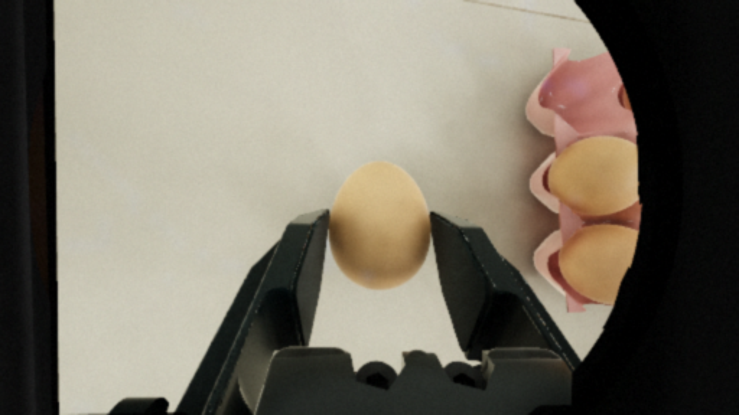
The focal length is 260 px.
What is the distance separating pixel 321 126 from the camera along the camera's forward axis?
151mm

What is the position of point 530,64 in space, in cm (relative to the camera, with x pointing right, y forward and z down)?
(11.1, 17.9, -9.9)

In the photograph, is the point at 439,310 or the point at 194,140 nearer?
the point at 194,140

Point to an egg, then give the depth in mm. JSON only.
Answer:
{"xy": [391, 215], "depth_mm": 92}

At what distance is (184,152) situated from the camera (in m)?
0.14

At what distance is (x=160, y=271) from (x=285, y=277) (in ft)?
0.38

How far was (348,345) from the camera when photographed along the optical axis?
149 mm

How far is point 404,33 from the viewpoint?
163 millimetres

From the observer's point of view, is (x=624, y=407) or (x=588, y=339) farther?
(x=588, y=339)

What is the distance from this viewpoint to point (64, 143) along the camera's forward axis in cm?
12.9

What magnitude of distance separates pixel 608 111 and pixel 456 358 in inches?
6.86

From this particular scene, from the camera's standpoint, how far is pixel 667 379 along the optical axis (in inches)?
0.46

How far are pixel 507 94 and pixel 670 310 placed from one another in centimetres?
19.8

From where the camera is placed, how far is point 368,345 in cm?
15.1

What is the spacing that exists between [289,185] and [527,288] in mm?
122

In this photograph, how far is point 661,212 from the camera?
0.01m

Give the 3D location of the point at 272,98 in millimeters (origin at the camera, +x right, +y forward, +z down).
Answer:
(-55, 147, -62)

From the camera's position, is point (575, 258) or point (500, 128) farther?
point (500, 128)
